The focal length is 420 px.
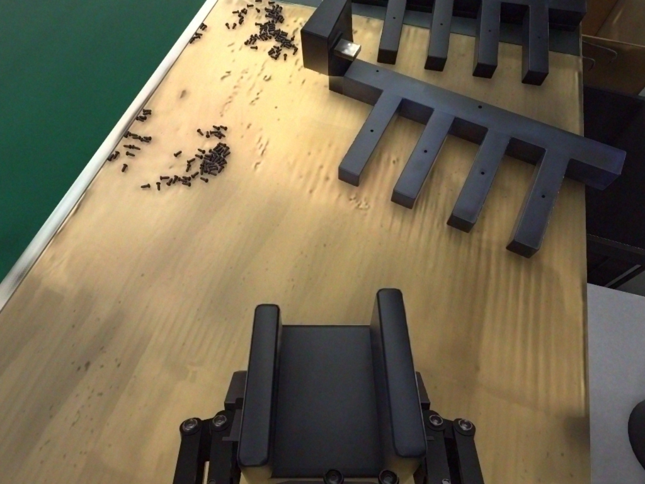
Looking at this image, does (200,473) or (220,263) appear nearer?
(200,473)

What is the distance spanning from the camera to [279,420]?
0.157 m

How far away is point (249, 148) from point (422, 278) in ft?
0.516

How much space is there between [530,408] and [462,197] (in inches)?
5.10

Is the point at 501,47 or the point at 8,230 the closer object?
the point at 8,230

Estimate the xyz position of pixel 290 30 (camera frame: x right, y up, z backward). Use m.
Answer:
(-0.029, 0.192, -0.380)

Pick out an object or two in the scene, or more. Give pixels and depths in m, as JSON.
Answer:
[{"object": "black rack", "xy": [516, 137], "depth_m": 0.292}]

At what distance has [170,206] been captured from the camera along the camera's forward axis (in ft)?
0.939

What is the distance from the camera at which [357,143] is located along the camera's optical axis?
0.966 ft

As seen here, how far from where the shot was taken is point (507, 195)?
0.294m

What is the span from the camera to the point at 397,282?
0.856 feet

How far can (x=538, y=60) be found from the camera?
341 mm

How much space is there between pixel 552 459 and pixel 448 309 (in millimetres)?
91

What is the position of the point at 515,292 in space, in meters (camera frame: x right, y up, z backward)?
(0.119, -0.031, -0.258)

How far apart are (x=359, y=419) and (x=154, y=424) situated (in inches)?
4.83

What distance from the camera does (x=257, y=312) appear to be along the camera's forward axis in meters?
0.169

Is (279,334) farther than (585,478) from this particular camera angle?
No

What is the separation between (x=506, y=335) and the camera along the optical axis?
9.65 inches
